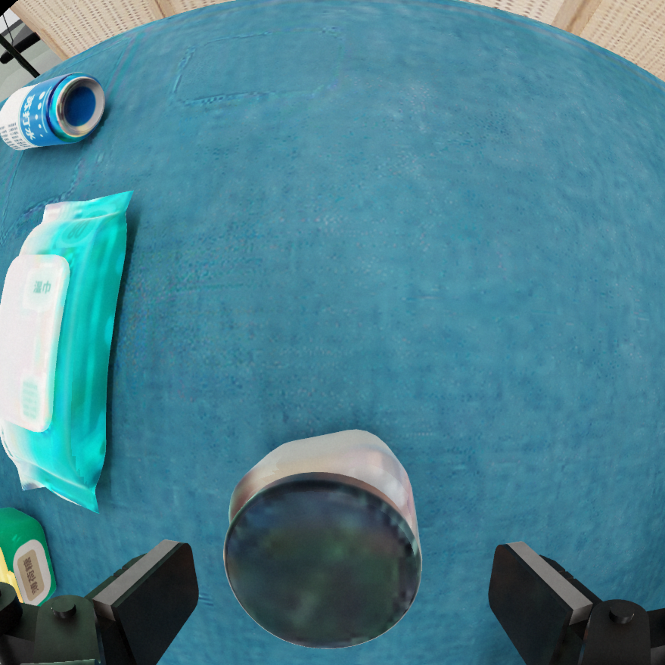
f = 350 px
Seen from the camera, the surface at (95, 251) lies at a depth of 15 cm.
For alignment with the surface at (287, 568), the direction of travel is left.
The off-center distance of the surface at (95, 251) from the gripper centerline is 15 cm to the left.
